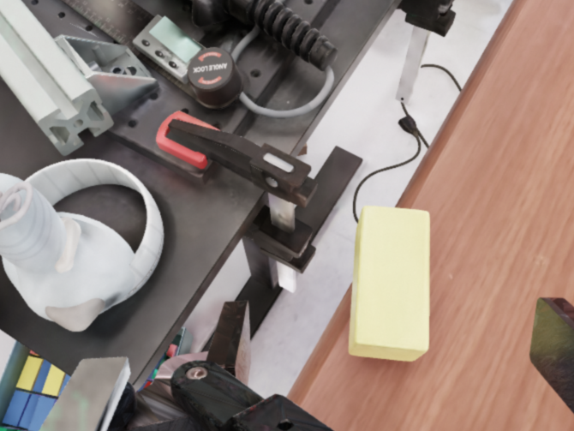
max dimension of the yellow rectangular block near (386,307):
6.3 cm
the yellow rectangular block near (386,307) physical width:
3.2 cm
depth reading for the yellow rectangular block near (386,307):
20.3 cm
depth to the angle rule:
34.4 cm
